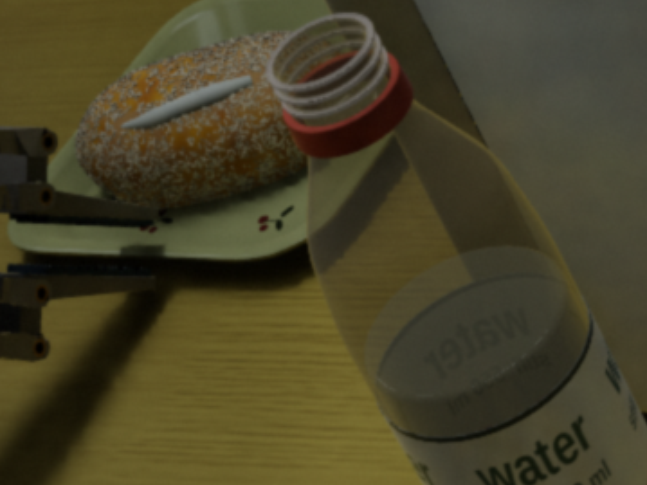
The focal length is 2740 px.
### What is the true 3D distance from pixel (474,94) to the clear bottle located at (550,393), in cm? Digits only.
10.4

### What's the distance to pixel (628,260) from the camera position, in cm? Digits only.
75.8

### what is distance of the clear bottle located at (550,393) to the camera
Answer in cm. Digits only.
66.8

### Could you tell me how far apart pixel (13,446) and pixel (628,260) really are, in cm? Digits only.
28.3

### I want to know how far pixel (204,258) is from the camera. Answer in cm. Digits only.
96.7

